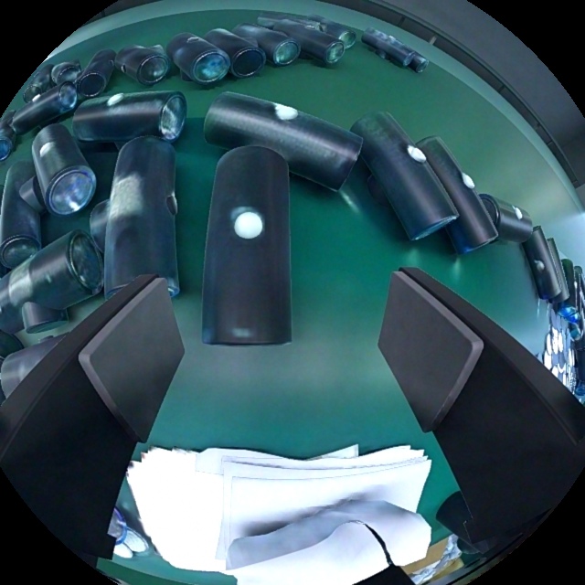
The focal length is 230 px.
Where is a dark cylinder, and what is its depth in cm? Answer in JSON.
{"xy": [252, 233], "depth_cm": 10.3}
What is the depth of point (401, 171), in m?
0.14
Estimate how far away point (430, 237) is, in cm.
19.6
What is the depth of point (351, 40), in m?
0.25
